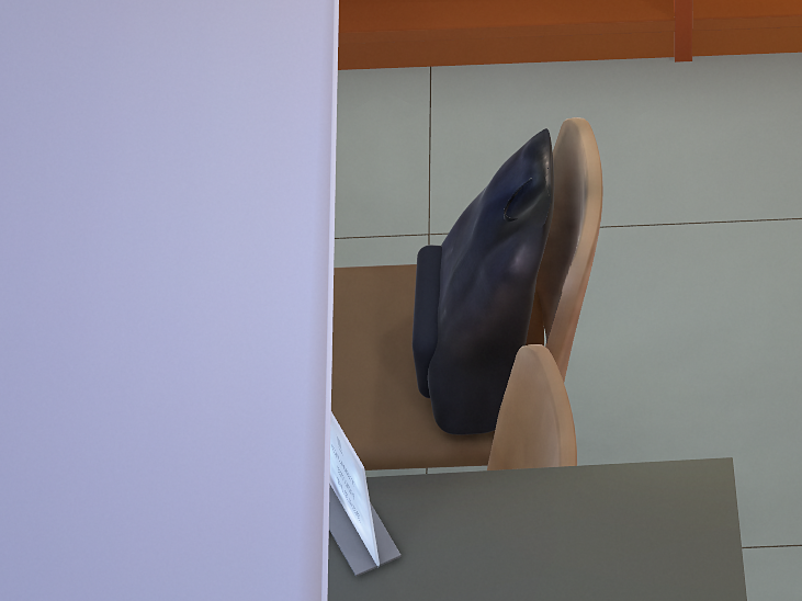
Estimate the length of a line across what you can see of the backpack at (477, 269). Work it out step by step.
Real size ≈ 44.1 cm
Endpoints: (443, 430), (499, 168)
Size in the image = √((499 - 443)² + (430 - 168)²) = 268 px
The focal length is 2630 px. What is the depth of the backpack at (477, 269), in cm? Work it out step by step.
Depth = focal length · real size / size in the image = 2630 · 44.1 / 268 = 432.8 cm
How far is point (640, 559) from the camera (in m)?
3.339
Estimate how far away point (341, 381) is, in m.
4.445
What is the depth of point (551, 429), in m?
3.897
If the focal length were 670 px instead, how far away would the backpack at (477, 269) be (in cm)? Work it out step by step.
Depth = focal length · real size / size in the image = 670 · 44.1 / 268 = 110.2 cm
